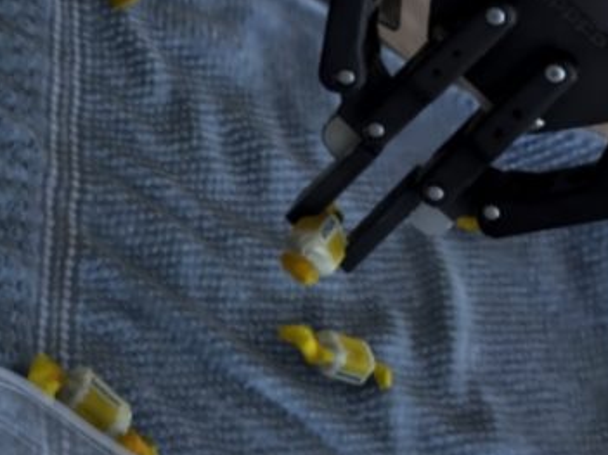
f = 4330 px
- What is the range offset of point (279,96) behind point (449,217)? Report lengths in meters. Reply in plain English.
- Point (279,96) sits deeper in the scene than point (449,217), by 0.26 m.
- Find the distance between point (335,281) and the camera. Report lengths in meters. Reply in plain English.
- Seen from the camera, point (335,281) lies at a depth of 1.54 m.
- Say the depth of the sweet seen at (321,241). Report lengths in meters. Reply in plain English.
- From where the picture was taken, the sweet seen at (321,241) is about 1.35 m away.
